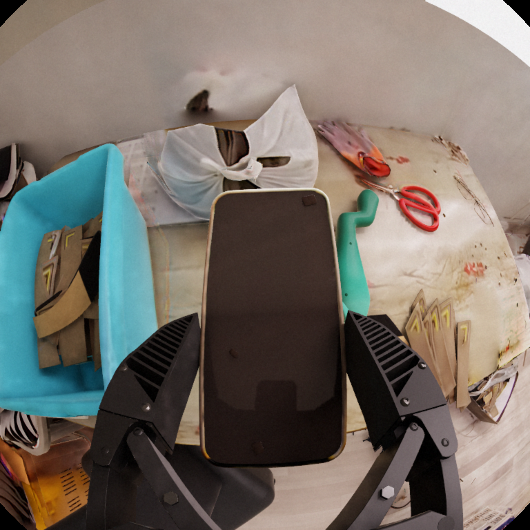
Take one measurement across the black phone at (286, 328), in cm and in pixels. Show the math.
Real span ≈ 7.5 cm
Edges: (200, 328), (344, 328)
Apparent span = 344 - 200 = 144 px
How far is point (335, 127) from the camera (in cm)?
48.4
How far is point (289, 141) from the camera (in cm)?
30.9
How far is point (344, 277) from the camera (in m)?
0.316
